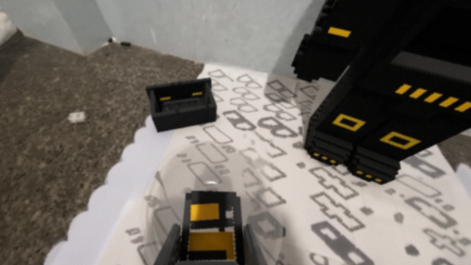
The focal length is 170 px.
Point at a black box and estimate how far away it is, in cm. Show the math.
Location: (161, 122)
Endpoints: (150, 109), (213, 98)
Size in pixels = sqrt((213 - 150)^2 + (109 - 98)^2) = 64 px
Physical size: about 10.8 cm
Depth = focal length * physical size / size in pixels = 170 * 10.8 / 64 = 28.7 cm
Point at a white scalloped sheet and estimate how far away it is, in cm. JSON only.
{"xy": [147, 146], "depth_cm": 28.5}
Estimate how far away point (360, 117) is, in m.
0.23
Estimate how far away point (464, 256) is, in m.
0.21
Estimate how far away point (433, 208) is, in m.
0.24
